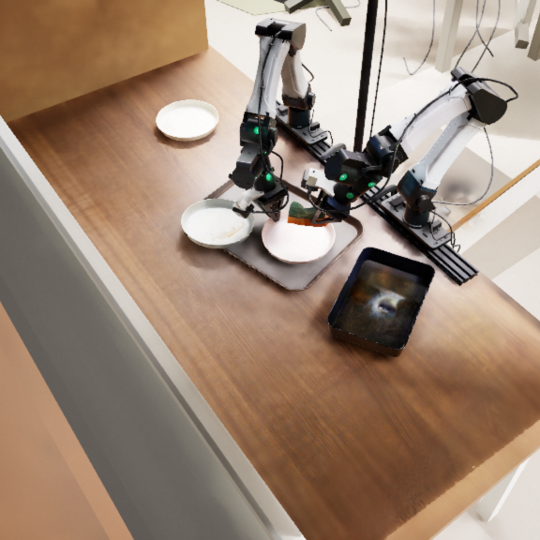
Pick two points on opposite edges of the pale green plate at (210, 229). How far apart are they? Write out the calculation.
Actual size ≈ 18.5 cm
Edges: (181, 223), (254, 223)
Size in pixels = 254 − 181 = 73 px
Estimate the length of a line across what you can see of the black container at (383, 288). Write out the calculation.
Actual size ≈ 18.5 cm
Edges: (344, 285), (417, 315)
Size in pixels = √((417 − 344)² + (315 − 285)²) = 79 px
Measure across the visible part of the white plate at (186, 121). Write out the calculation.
Actual size ≈ 18.6 cm
Edges: (155, 120), (218, 120)
Size in pixels = 218 − 155 = 63 px
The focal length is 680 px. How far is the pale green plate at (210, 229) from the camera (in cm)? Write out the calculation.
Depth = focal length × actual size ÷ size in pixels = 680 × 18.5 ÷ 73 = 172.3 cm
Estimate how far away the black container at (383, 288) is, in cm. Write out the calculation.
Depth = focal length × actual size ÷ size in pixels = 680 × 18.5 ÷ 79 = 159.2 cm
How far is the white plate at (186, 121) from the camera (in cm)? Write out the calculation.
Depth = focal length × actual size ÷ size in pixels = 680 × 18.6 ÷ 63 = 200.8 cm
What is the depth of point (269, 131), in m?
1.602
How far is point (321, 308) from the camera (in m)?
1.595
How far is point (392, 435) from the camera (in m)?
1.384
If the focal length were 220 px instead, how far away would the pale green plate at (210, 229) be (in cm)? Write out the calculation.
Depth = focal length × actual size ÷ size in pixels = 220 × 18.5 ÷ 73 = 55.8 cm
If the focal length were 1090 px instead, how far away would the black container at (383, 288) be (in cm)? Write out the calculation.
Depth = focal length × actual size ÷ size in pixels = 1090 × 18.5 ÷ 79 = 255.3 cm
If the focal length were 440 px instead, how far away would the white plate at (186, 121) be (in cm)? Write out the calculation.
Depth = focal length × actual size ÷ size in pixels = 440 × 18.6 ÷ 63 = 129.9 cm
